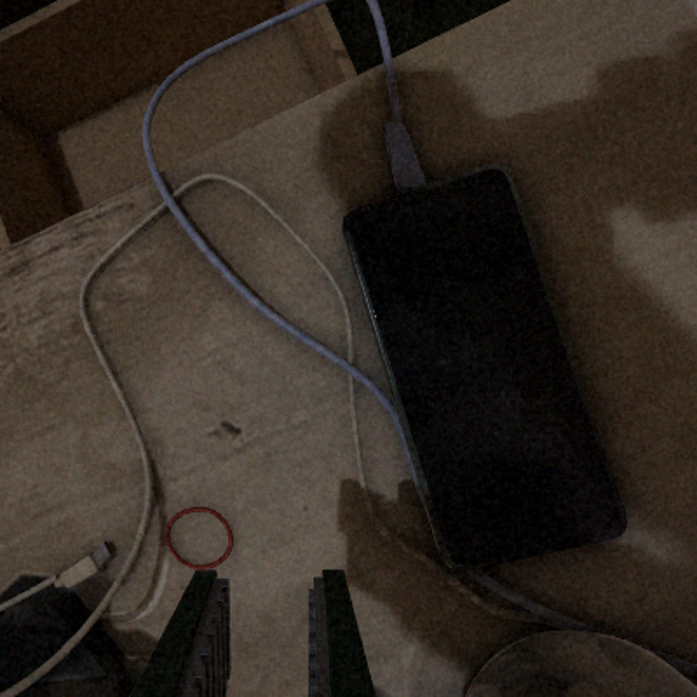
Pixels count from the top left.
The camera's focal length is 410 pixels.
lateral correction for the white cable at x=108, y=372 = left
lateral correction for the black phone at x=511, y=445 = right
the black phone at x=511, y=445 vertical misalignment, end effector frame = up by 0.011 meters
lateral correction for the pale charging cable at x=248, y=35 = left
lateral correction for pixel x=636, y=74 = right
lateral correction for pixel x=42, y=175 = left
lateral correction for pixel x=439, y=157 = right
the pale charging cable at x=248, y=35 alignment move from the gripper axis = left by 0.026 meters, then up by 0.231 meters
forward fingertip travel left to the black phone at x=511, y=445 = 0.087 meters
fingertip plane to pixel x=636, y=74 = 0.115 meters
